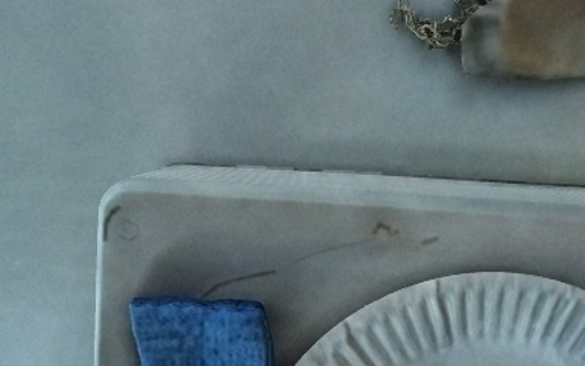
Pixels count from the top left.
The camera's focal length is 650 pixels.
Input: Estimate how far from the lens the spot at (x=142, y=265) is. Report lengths in cm.
Output: 30.1
Input: From this vantage point, how far off is the spot at (x=546, y=362) (cm)?
Output: 30.7
Input: Judging from the image, how far is the spot at (x=376, y=351) from the spot at (x=230, y=228) (cm)?
Output: 8.7
Input: Less than 17 centimeters from the camera: is that where the spot at (x=134, y=208) is? (yes/no)
Output: No
